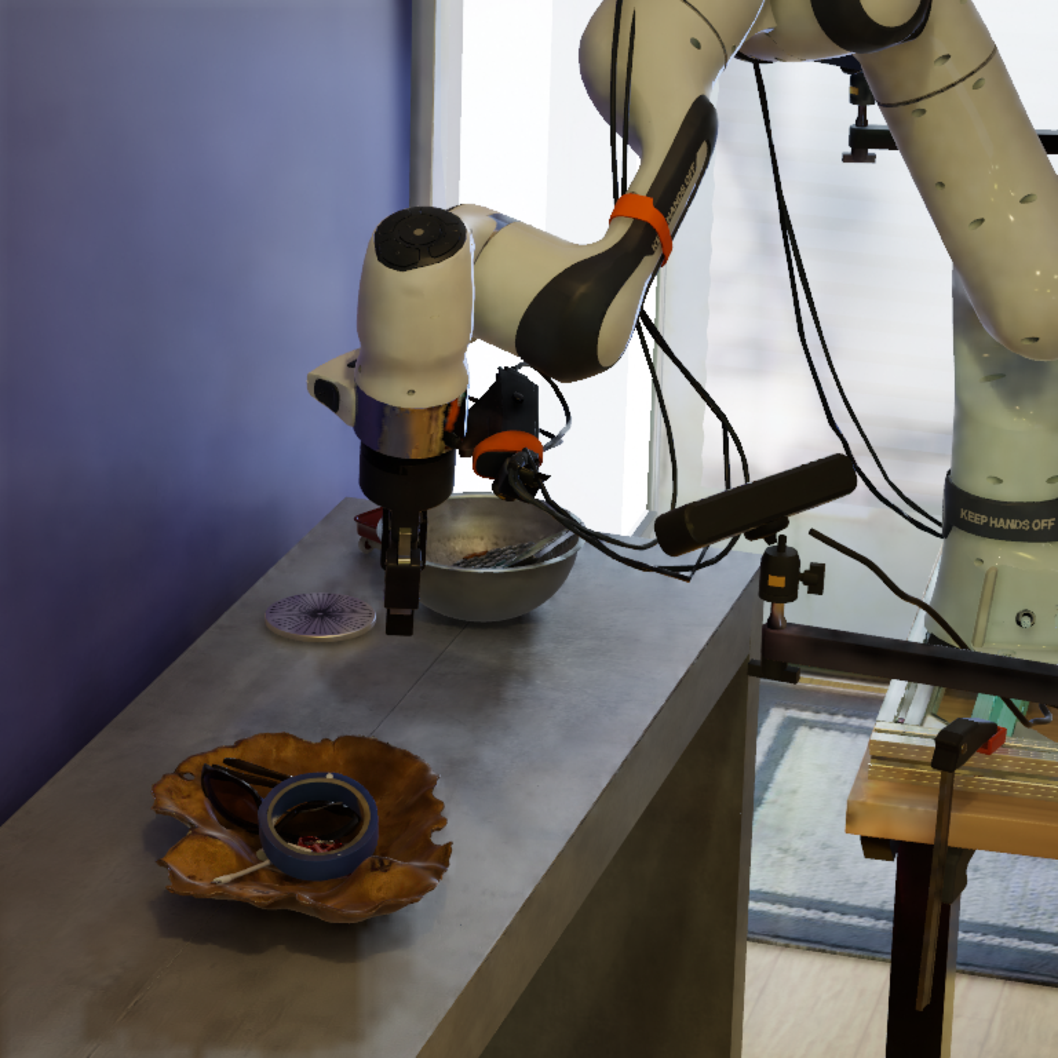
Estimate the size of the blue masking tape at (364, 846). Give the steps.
Actual size ≈ 9.4 cm
Edges: (259, 831), (377, 822)
Size in the image = √((377 - 259)² + (831 - 822)²) = 118 px
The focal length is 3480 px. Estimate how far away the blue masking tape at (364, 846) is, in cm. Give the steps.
Distance = focal length × actual size / size in the image = 3480 × 9.4 / 118 = 277.2 cm
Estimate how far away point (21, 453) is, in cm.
283.7
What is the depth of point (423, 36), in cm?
369.9
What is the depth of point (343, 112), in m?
3.521
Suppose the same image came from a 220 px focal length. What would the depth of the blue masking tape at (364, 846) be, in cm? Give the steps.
Distance = focal length × actual size / size in the image = 220 × 9.4 / 118 = 17.5 cm
